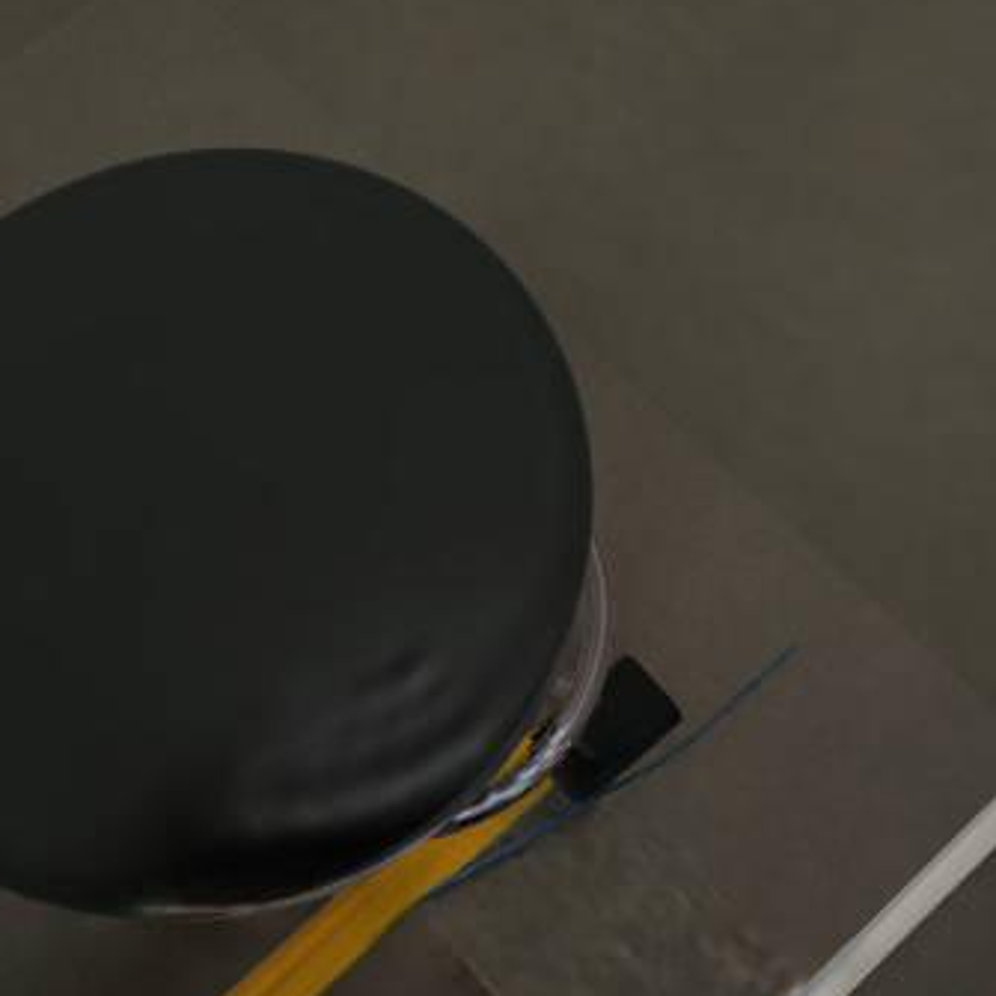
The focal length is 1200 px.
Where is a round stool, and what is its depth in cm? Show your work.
Location: (307, 393)
Edge pixels: (138, 157), (253, 915)
Size in the image = √((253 − 138)² + (915 − 157)²) = 767 px
Physical size ≈ 30.2 cm
Depth = focal length × physical size ÷ size in the image = 1200 × 30.2 ÷ 767 = 47.2 cm
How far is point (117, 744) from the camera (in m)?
0.409
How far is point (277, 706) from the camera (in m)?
0.408
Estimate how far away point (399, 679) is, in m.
0.410
